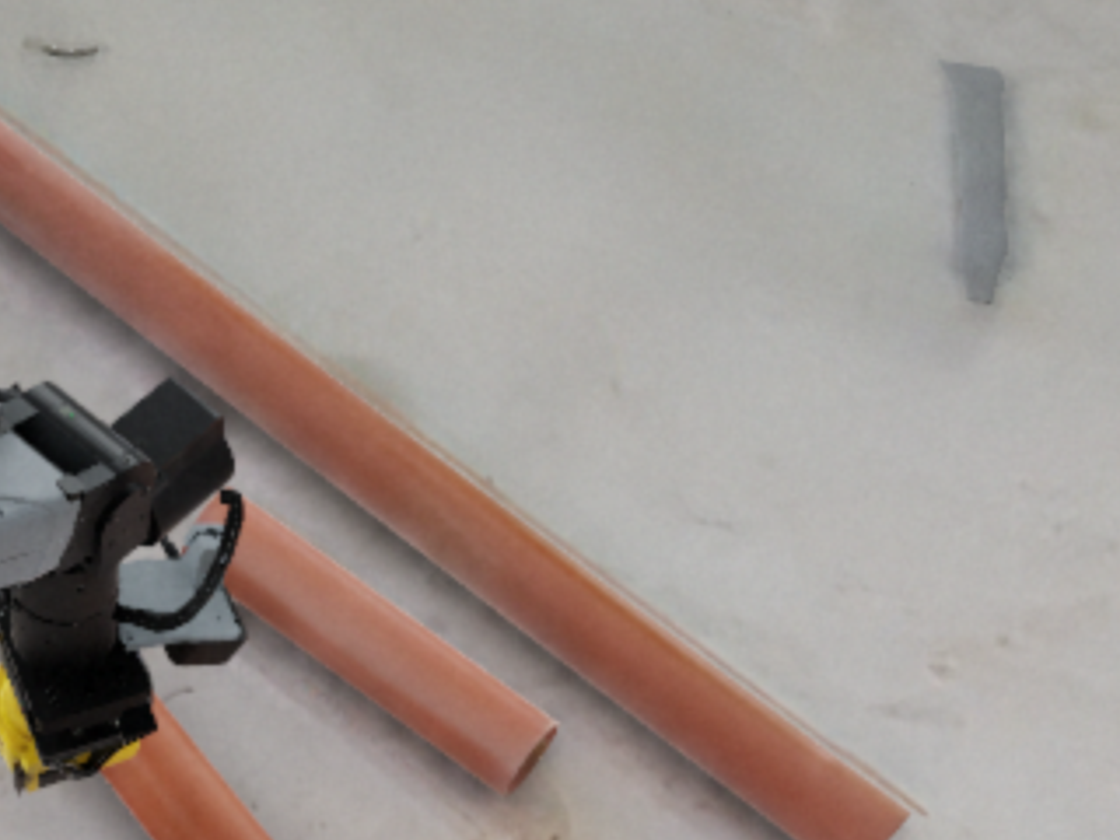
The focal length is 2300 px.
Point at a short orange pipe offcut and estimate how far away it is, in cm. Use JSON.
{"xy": [351, 614], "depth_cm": 143.7}
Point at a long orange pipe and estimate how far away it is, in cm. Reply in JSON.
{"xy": [351, 453], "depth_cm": 149.9}
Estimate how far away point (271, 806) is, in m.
1.434
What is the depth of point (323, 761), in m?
1.452
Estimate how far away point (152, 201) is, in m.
1.648
